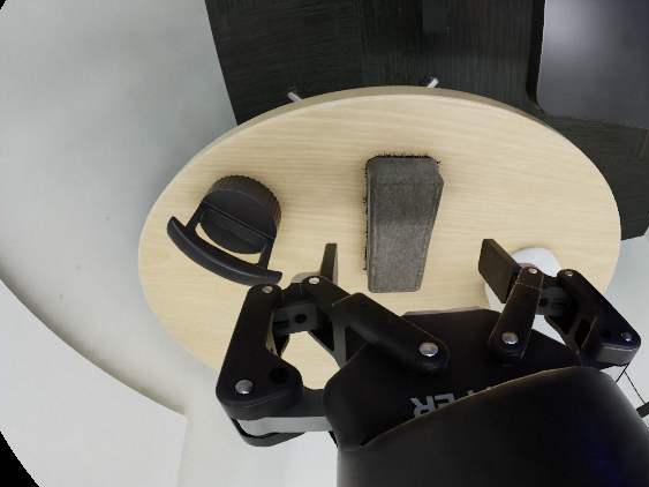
### the dark grey whiteboard eraser near 397,232 how wide
[A] 25.6 cm
[B] 11.7 cm
[C] 5.4 cm
[C]

### Tell me the distance from the viewpoint to the dark grey whiteboard eraser near 397,232.
[A] 21.1 cm
[B] 14.6 cm
[C] 10.0 cm
[A]

### How far would I have to move to get from the dark grey whiteboard eraser near 397,232 to the black lid near 254,218 in a straight line?
[A] 10.9 cm
[B] 20.9 cm
[A]

